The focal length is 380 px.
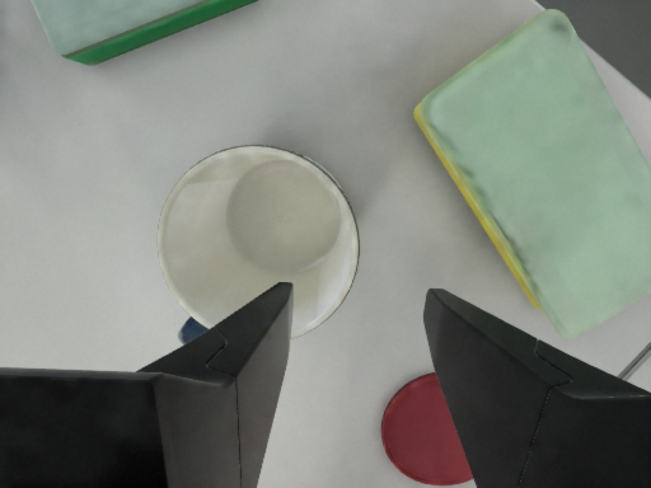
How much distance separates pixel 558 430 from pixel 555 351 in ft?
0.06

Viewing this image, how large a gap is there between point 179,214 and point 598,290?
0.22 meters

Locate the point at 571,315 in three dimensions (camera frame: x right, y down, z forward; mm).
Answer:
(135, 39, 211)

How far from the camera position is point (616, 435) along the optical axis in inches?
1.84

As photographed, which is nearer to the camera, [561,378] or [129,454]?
[129,454]

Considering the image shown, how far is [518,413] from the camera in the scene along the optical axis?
65mm

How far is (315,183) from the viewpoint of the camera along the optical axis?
0.777 ft

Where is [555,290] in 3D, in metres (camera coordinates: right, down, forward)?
(0.124, 0.025, 0.209)

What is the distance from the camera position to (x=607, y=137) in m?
0.19

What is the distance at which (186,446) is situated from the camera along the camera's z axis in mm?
42

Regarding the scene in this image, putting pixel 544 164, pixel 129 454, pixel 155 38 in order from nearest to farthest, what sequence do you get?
pixel 129 454 < pixel 544 164 < pixel 155 38

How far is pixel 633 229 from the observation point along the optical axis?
0.20 metres

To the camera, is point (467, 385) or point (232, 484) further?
point (467, 385)

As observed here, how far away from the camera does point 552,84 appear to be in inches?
7.44

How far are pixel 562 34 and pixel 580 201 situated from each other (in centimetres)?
8.2

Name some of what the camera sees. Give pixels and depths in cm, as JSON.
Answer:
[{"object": "green-topped yellow block", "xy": [499, 111], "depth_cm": 19.1}]

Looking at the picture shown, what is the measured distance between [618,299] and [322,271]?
16.2cm

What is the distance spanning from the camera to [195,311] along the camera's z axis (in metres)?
0.15
